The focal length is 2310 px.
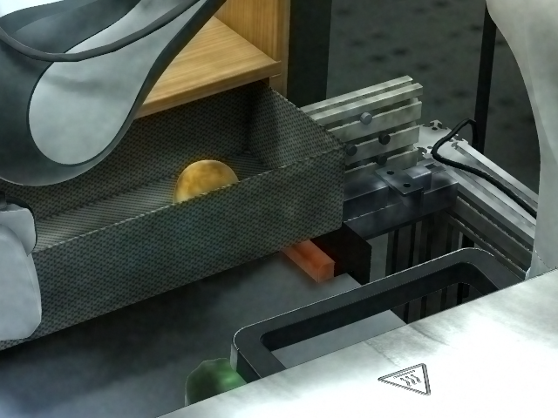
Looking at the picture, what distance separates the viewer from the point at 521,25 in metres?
1.682

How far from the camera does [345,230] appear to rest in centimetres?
183.7

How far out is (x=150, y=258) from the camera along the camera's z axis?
160.9 centimetres

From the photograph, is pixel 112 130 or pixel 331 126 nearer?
pixel 112 130

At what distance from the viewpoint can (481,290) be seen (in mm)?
1459

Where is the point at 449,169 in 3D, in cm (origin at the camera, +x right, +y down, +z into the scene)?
(16.1, -3.8, 218.5)

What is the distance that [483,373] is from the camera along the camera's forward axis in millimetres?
1350

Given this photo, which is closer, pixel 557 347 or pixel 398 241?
pixel 557 347

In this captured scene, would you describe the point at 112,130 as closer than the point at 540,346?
Yes

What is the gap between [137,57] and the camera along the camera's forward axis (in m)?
1.223

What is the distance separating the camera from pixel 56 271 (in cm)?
156.2

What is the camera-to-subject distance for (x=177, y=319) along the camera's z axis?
5.765 ft

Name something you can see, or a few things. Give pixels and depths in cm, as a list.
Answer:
- black cord (513, 197): 208.6 cm

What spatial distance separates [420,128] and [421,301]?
184 mm

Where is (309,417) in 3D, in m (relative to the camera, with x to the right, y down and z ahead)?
(0.018, 0.118, 1.309)

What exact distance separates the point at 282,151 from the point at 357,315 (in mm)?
343

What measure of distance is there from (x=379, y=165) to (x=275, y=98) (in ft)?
1.315

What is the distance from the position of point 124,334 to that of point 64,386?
77 mm
